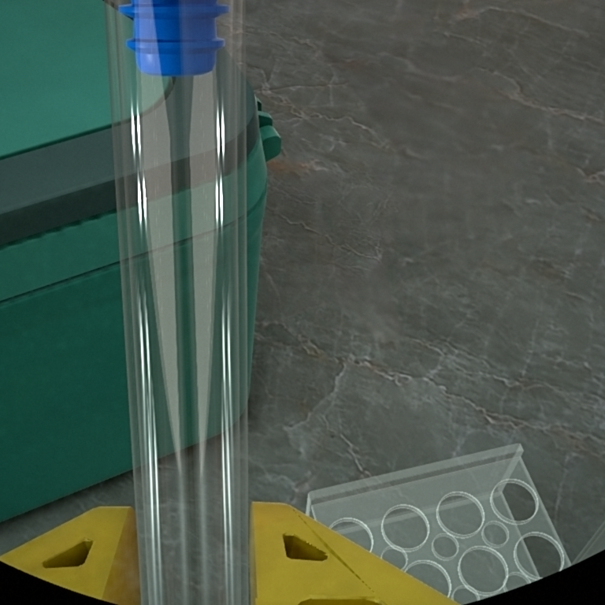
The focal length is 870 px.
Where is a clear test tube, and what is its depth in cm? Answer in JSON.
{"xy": [154, 116], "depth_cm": 8.8}
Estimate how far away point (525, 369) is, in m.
0.355
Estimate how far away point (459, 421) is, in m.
0.340
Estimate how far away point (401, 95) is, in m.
0.456
